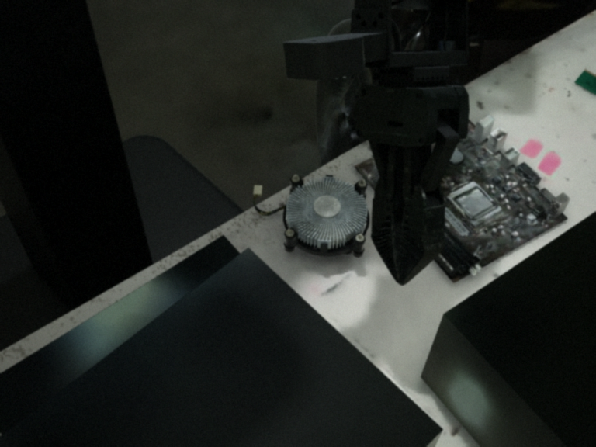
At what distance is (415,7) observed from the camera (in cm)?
63.8

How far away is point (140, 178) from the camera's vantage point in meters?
1.483

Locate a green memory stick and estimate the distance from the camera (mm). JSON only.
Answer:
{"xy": [590, 78], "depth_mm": 1014}

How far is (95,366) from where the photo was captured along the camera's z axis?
2.052 feet

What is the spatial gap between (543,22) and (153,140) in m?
0.794

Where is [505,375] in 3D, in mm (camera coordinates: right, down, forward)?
(169, 124, 625)

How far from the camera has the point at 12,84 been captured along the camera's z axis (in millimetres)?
857

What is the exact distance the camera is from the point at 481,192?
0.894 meters

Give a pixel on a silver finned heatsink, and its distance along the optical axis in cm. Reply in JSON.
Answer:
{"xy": [324, 209], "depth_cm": 82.2}

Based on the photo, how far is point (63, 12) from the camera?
2.774 feet

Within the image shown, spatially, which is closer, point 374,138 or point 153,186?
point 374,138

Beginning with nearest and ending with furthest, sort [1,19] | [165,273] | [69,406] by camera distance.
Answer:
[69,406] → [165,273] → [1,19]

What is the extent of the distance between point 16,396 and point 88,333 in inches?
3.22

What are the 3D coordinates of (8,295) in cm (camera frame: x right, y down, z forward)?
(-50.0, 12.4, 132.7)

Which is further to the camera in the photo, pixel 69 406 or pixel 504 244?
pixel 504 244

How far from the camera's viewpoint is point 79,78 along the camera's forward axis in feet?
3.030

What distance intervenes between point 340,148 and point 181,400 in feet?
3.437

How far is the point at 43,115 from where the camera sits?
91.8 centimetres

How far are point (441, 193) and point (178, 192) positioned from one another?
88.5cm
